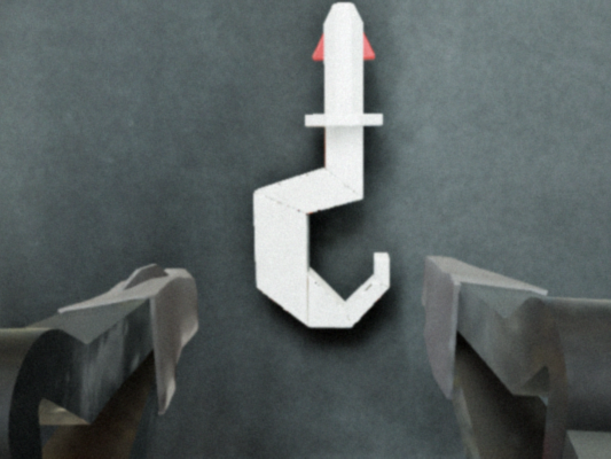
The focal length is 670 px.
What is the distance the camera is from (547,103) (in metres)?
0.19

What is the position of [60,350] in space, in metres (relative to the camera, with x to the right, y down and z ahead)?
(-0.031, 0.015, 0.086)

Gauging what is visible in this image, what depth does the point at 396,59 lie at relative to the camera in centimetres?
18.7

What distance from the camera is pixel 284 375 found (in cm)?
19.3

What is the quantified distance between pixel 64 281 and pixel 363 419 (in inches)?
3.72

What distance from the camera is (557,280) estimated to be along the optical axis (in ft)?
0.62

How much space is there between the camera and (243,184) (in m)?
0.19

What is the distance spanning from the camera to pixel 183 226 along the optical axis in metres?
0.19

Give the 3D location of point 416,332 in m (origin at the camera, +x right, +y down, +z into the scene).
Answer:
(0.032, 0.029, 0.192)

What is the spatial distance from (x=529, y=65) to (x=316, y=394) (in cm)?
11.0

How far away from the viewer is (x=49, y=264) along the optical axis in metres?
0.19

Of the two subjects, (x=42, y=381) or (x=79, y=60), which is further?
(x=79, y=60)

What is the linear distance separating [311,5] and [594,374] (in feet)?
0.46

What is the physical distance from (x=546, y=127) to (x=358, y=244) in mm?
62

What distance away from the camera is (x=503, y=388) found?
0.12m

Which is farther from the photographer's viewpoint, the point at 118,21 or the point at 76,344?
the point at 118,21

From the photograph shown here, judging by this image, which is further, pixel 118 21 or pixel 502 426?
pixel 118 21
